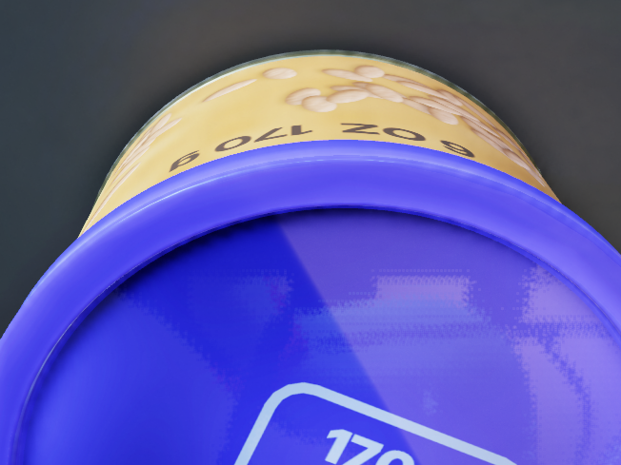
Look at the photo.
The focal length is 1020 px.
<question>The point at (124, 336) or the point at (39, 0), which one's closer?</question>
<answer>point at (124, 336)</answer>
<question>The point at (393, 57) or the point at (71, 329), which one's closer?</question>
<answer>point at (71, 329)</answer>
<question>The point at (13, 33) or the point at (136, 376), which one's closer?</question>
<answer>point at (136, 376)</answer>
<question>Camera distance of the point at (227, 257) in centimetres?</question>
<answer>10.9</answer>
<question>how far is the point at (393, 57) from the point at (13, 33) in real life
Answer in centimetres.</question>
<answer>6.1</answer>
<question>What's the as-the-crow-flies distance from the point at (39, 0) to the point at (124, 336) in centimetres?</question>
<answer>7.1</answer>
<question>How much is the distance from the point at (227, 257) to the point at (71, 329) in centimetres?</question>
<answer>1.9</answer>
